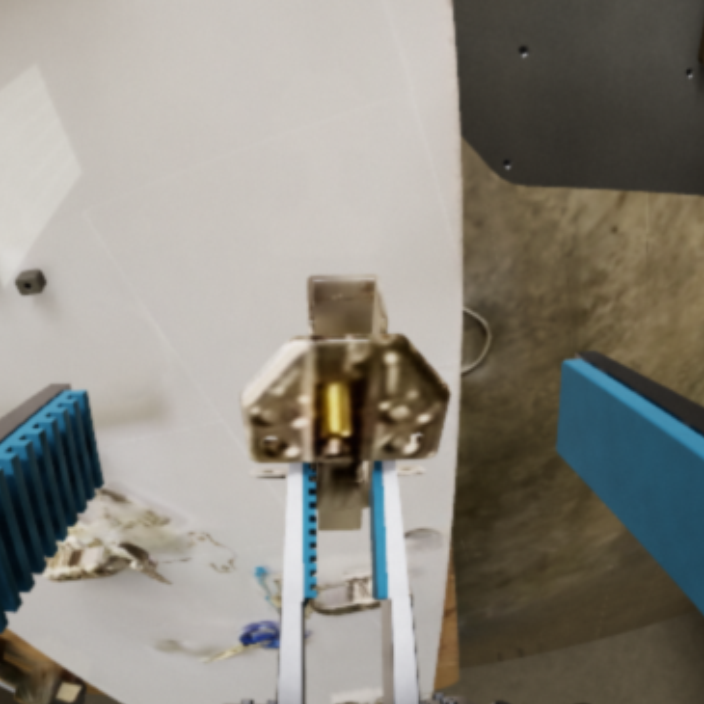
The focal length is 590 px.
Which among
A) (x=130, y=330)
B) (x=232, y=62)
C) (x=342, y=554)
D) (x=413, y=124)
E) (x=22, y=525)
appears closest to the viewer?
(x=22, y=525)

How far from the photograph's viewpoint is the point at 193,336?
270 mm

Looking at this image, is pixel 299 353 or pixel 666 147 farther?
pixel 666 147

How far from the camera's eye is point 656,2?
1.716 feet

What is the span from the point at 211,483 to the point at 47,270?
0.566 feet

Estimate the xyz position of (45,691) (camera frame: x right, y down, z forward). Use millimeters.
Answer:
(-429, 508, 677)

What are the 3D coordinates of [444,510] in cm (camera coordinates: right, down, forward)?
(6.4, 10.8, 39.0)

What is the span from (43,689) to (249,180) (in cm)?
83.3

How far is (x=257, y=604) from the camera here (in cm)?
49.1

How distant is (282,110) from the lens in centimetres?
19.9

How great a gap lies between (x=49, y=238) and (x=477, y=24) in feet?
1.67

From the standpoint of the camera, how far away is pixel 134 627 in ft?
1.77

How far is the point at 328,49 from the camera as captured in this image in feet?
0.60

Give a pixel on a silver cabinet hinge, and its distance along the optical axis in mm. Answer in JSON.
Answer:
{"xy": [357, 400], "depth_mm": 147}

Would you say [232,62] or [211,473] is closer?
[232,62]

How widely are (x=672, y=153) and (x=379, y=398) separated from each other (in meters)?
0.71

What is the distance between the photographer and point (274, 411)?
0.15 m

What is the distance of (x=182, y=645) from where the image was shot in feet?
1.89
